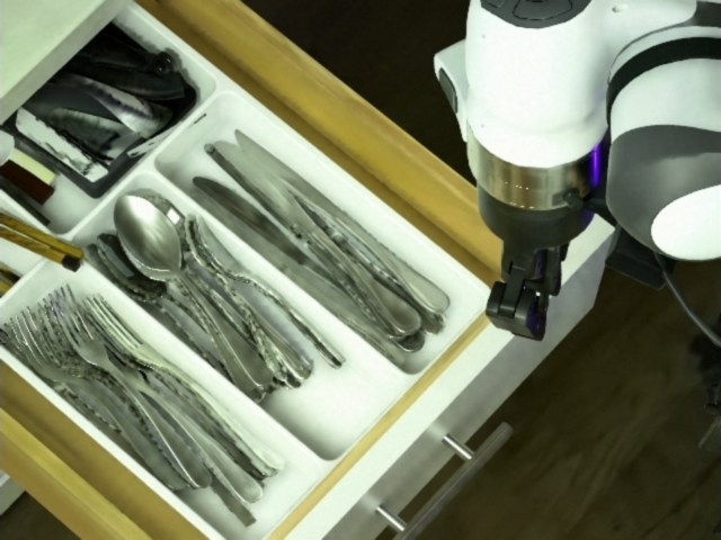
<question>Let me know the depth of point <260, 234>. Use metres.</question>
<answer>2.24</answer>
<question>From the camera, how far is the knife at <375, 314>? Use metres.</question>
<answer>2.21</answer>
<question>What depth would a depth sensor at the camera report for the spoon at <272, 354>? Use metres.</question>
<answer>2.19</answer>
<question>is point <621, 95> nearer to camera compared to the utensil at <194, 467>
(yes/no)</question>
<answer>Yes</answer>
